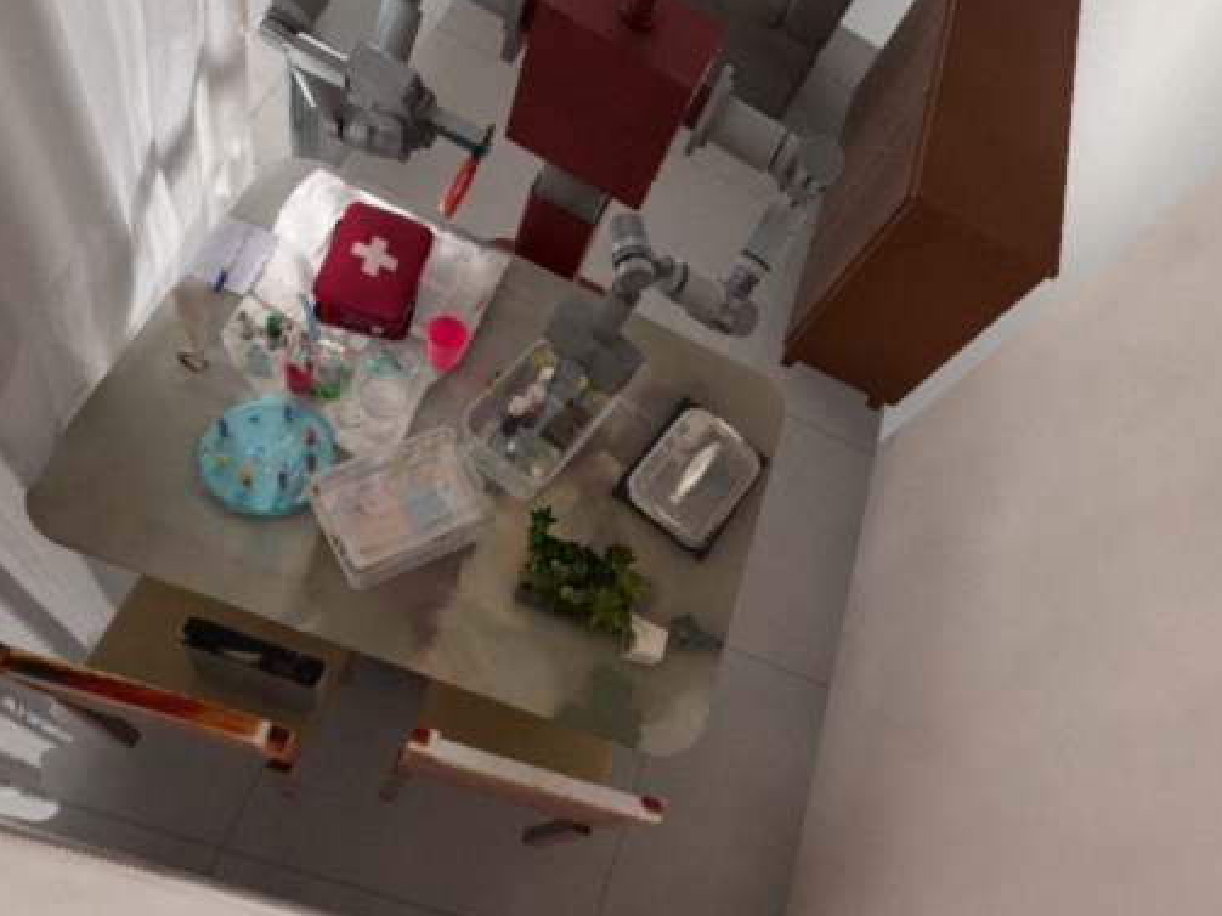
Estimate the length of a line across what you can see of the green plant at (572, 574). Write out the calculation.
True size: about 18.9 cm
Edges: (527, 551), (629, 604)
Size in pixels = sqrt((629 - 527)^2 + (604 - 551)^2) = 115 px
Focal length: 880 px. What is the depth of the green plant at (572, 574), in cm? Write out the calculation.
Depth = focal length * true size / size in pixels = 880 * 18.9 / 115 = 144.6 cm
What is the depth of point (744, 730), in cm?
233.7
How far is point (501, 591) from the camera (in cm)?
144.9
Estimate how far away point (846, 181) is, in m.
2.857
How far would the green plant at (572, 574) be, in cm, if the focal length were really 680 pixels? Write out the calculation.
Depth = focal length * true size / size in pixels = 680 * 18.9 / 115 = 111.8 cm
